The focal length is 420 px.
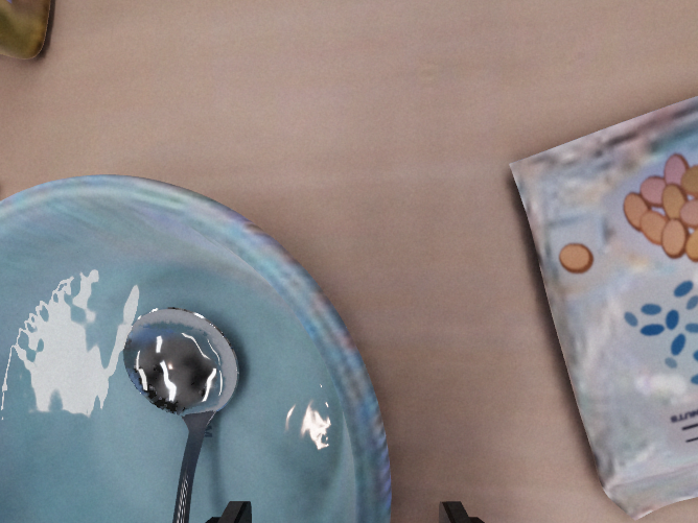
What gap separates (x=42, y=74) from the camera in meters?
0.301

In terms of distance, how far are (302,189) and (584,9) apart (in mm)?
172

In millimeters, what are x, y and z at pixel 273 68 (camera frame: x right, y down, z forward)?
(-45, -112, 265)

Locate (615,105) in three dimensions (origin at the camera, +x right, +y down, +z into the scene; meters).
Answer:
(0.136, -0.077, 0.224)

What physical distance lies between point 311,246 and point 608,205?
156mm

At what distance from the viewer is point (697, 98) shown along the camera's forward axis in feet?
0.682

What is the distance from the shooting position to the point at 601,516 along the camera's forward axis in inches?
8.37

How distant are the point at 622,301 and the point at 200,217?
0.608 ft

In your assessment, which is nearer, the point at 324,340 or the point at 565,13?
the point at 324,340

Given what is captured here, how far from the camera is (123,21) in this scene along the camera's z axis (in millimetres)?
288

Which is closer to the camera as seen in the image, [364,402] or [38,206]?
[364,402]

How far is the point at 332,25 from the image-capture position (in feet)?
0.847

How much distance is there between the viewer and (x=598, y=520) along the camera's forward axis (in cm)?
21.3

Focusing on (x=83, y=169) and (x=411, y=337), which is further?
(x=83, y=169)

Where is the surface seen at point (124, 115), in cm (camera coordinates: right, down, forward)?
(-14.6, -9.2, 28.6)

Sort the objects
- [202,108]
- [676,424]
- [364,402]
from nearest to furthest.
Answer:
[364,402] < [676,424] < [202,108]

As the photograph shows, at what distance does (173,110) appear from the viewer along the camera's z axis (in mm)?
278

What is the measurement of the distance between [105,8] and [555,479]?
15.73 inches

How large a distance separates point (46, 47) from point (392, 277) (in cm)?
28.0

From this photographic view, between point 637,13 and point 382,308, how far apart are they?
0.642 ft

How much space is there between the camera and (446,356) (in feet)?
0.770

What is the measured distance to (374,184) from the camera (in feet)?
0.816

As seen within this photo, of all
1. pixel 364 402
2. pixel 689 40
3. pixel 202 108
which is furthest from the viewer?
pixel 202 108
